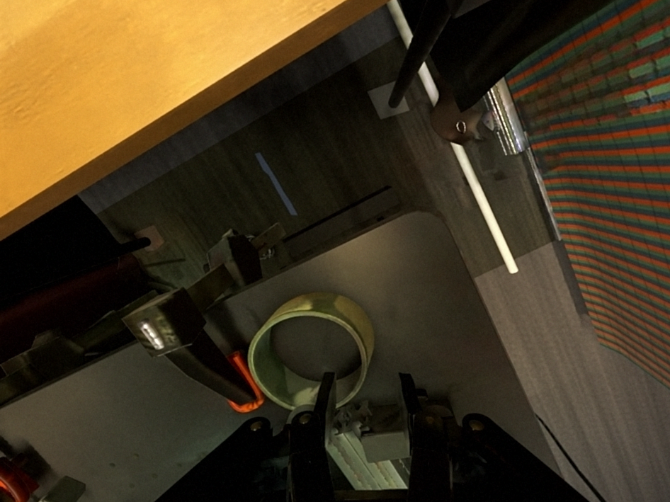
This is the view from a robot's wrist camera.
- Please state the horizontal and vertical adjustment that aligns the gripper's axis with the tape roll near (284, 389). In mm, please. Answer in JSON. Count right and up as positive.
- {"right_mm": -61, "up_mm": -27}
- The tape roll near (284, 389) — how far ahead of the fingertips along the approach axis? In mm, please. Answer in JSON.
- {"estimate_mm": 42}
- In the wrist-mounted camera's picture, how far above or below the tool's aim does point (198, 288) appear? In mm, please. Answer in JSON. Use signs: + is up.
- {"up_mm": 50}
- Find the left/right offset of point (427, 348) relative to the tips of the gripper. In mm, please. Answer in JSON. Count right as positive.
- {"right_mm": 47}
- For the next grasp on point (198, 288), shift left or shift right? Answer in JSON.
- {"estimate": "left"}
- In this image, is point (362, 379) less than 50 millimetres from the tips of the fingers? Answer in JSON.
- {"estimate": true}
